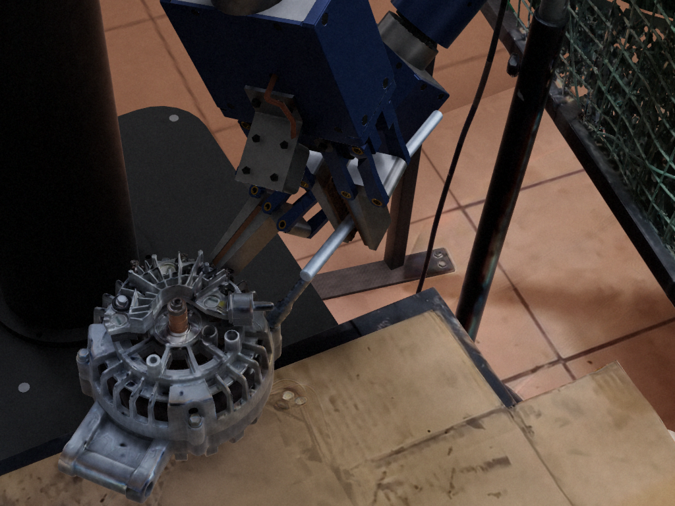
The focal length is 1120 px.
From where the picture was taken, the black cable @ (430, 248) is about 136.0cm away.
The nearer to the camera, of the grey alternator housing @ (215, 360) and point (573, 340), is the grey alternator housing @ (215, 360).
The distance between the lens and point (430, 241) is 134.6cm.
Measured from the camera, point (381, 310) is 92.6cm away.
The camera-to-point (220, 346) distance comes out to 77.0cm.
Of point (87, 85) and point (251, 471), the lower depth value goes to point (251, 471).
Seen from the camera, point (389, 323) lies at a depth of 91.8cm.
